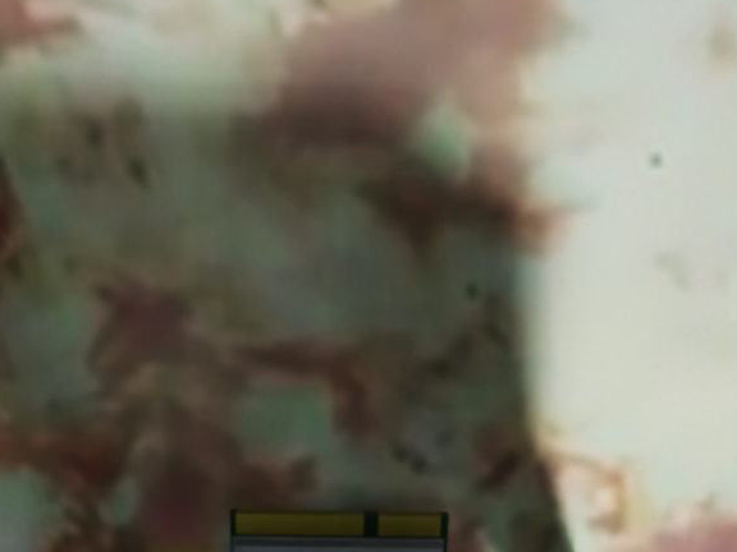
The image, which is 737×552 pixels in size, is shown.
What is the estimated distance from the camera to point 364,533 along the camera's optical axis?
0.343 feet

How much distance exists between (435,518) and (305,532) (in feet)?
0.053

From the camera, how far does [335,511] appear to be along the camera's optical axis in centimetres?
10.4

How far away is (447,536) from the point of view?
10.5 centimetres

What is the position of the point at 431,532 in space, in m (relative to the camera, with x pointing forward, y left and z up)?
(0.105, -0.008, -0.032)

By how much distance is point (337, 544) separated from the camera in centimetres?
10.4

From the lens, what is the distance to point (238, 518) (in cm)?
10.4

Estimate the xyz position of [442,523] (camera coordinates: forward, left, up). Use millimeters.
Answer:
(104, -9, -31)

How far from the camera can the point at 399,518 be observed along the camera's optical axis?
10.4 cm

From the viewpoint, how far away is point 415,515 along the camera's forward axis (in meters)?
0.104

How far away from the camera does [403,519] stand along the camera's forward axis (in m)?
0.104

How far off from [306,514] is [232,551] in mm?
11

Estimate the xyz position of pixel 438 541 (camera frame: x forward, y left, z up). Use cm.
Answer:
(10.5, -0.9, -3.3)

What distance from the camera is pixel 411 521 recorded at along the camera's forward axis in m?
0.104
